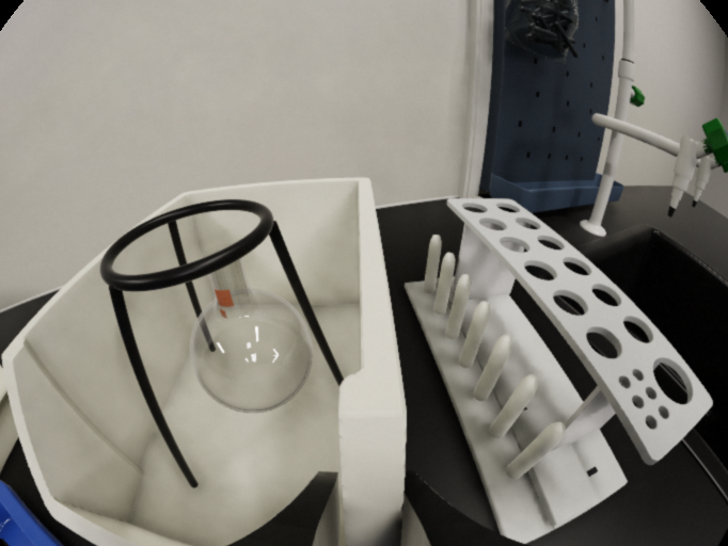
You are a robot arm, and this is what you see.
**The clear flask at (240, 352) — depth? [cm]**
about 13.8 centimetres

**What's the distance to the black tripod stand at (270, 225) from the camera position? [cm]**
about 11.7 centimetres

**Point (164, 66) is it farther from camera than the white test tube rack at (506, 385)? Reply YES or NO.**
YES

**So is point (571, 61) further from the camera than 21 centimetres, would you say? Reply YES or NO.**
YES

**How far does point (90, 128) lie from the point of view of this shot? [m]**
about 0.233 metres

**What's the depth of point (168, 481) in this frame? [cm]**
about 12.2 centimetres

